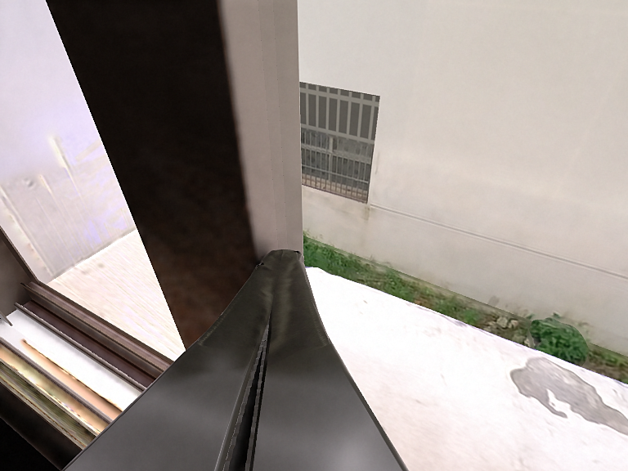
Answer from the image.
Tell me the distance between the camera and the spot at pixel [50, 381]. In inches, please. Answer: 10.3 inches
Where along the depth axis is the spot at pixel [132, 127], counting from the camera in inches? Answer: 2.8 inches
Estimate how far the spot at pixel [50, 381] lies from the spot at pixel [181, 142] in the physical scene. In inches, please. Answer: 11.2 inches
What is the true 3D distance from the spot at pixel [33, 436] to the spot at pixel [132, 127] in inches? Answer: 11.0 inches
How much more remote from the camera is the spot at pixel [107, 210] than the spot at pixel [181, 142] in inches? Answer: 14.4 inches
